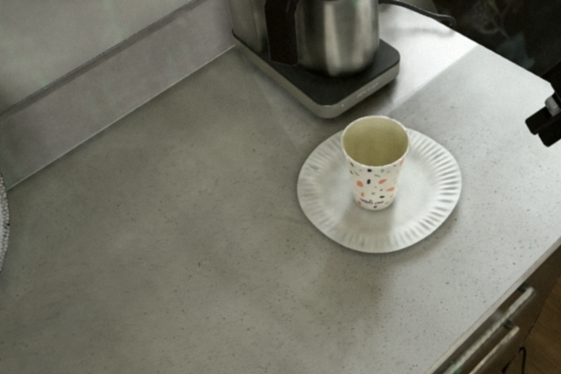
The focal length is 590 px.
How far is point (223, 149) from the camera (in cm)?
91.1
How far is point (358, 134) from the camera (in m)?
0.788
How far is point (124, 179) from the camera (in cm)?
89.3
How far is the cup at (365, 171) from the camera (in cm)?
81.3
